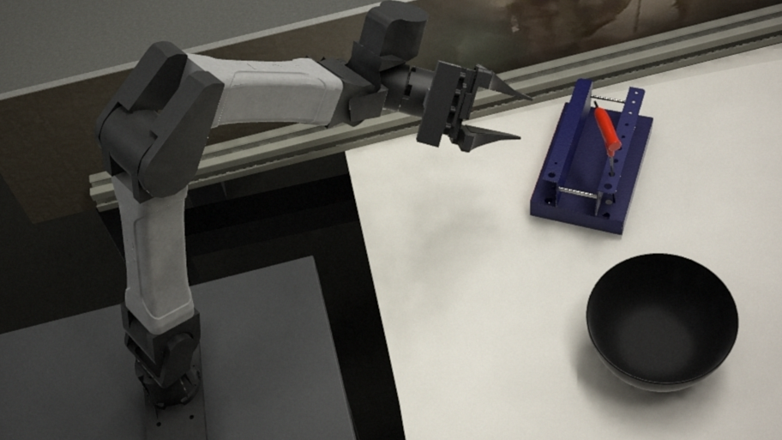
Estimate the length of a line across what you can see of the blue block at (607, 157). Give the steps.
Actual size ~ 12.5 cm
Opposite edges: (550, 141), (641, 167)
Size in the image = sqrt((641 - 550)**2 + (167 - 141)**2) = 95 px
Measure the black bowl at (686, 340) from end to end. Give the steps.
Actual size ~ 16.2 cm
Opposite edges: (609, 268), (713, 372)
Size in the image = sqrt((713 - 609)**2 + (372 - 268)**2) = 147 px
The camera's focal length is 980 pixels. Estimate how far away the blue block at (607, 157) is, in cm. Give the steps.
Depth = focal length * actual size / size in the image = 980 * 12.5 / 95 = 128.9 cm
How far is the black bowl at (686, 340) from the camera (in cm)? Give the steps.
Depth = focal length * actual size / size in the image = 980 * 16.2 / 147 = 108.0 cm
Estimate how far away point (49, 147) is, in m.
1.377
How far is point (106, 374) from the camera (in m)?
1.244
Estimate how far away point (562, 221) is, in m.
1.288
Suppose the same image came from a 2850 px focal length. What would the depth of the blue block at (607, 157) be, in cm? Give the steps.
Depth = focal length * actual size / size in the image = 2850 * 12.5 / 95 = 375.0 cm
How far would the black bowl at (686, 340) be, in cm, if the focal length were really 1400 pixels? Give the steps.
Depth = focal length * actual size / size in the image = 1400 * 16.2 / 147 = 154.3 cm
